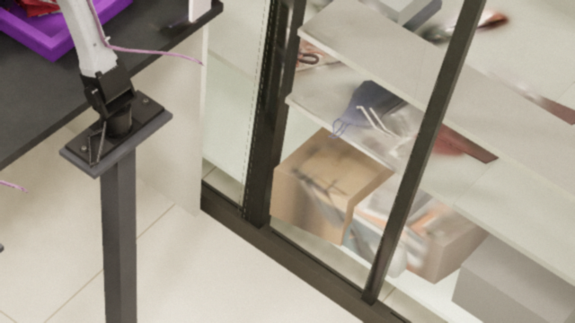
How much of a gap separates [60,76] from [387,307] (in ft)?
3.357

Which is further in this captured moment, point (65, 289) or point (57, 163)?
point (57, 163)

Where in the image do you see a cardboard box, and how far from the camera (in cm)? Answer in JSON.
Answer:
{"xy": [301, 193], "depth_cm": 325.1}

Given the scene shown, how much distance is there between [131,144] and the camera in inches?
106.03

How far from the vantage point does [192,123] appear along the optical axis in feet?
10.845

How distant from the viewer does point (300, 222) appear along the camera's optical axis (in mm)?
3328

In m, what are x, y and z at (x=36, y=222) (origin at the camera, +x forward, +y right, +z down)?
(3.501, -0.645, 0.156)

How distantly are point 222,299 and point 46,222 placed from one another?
0.509 metres

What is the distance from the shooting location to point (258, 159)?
10.783 feet

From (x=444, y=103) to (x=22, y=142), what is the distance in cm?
84.5

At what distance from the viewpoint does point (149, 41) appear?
9.570ft

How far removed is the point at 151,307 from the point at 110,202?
582 mm

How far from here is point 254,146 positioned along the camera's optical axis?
326.3 cm

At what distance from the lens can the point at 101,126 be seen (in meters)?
2.682

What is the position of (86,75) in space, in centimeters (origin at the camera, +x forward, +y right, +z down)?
(260.9, -38.4, -16.4)

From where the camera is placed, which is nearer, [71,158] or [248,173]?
[71,158]

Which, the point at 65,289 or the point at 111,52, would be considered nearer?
the point at 111,52

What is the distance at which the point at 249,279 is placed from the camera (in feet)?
11.257
